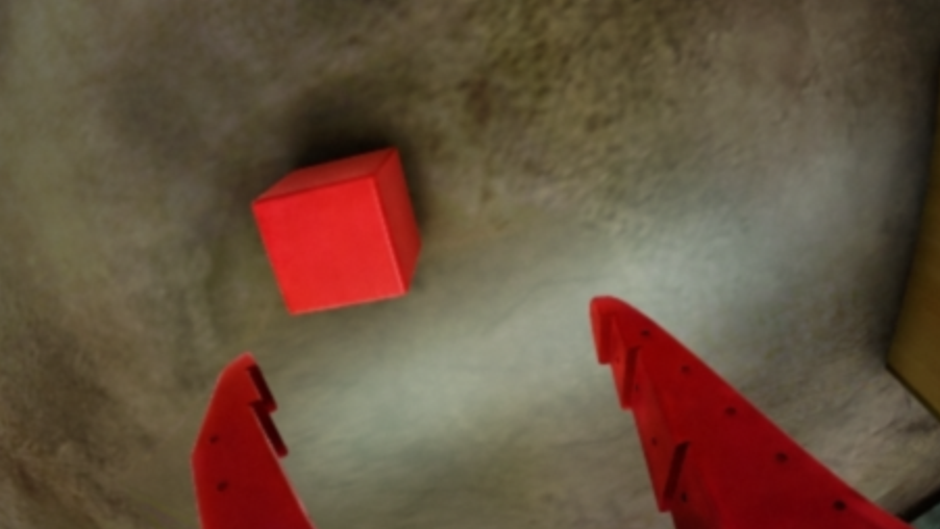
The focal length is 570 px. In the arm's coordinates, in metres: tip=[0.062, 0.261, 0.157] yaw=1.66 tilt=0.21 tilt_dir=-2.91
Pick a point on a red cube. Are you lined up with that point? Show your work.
Red cube: pixel (330, 261)
Spot straight below the gripper: (493, 188)
Gap right in the image: about -0.046 m
Gap up in the image: about -0.005 m
Image right, in the arm's axes = (cos(yaw), sin(yaw)) = (cos(1.66), sin(1.66)) = (-0.089, 0.996)
Image up, in the arm's axes = (-sin(yaw), cos(yaw)) = (-0.996, -0.089)
Move = gap right * image right + gap up * image up = -0.046 * (-0.089, 0.996) + (-0.005) * (-0.996, -0.089) = (0.009, -0.045) m
Goal = tip + move = (0.062, 0.261) + (0.009, -0.045) = (0.071, 0.216) m
Distance to move = sqrt(0.009^2 + (-0.045)^2) = 0.046 m
Lined up (within 0.02 m)? 0.046 >= 0.02, so no
